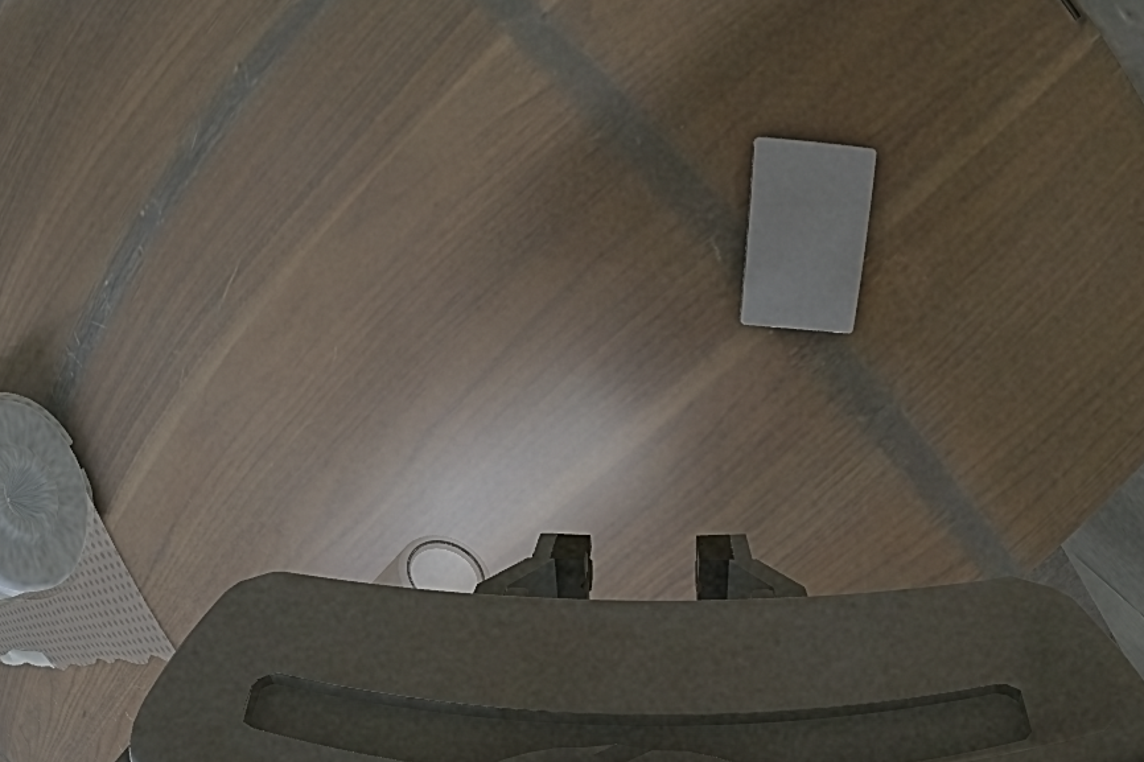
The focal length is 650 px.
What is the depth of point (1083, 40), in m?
0.259
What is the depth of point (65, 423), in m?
0.298
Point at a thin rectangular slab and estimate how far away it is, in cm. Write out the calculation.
Location: (822, 213)
Edges: (799, 328), (815, 141)
Span in pixels = √((815 − 799)² + (328 − 141)²) = 188 px
True span ≈ 8.2 cm
Depth = focal length × true span ÷ span in pixels = 650 × 8.2 ÷ 188 = 28.4 cm
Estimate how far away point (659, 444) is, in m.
0.299
